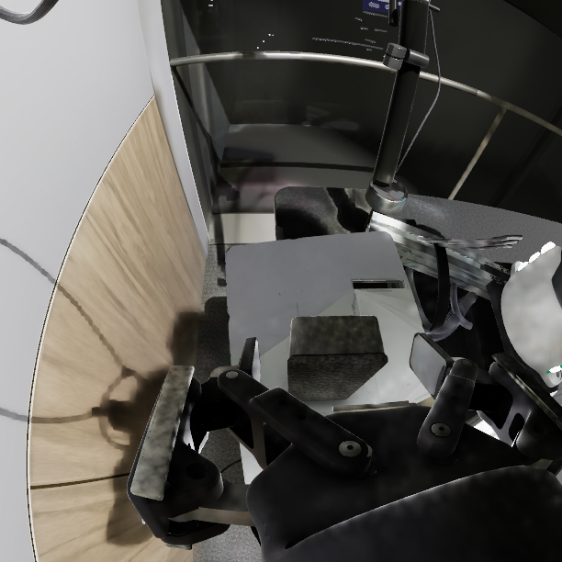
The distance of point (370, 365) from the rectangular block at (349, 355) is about 0.5 inches.
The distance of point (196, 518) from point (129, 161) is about 27.4 inches.
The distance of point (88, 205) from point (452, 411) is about 22.0 inches.
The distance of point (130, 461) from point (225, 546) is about 28.8 inches.
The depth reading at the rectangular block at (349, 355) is 5.6 inches.
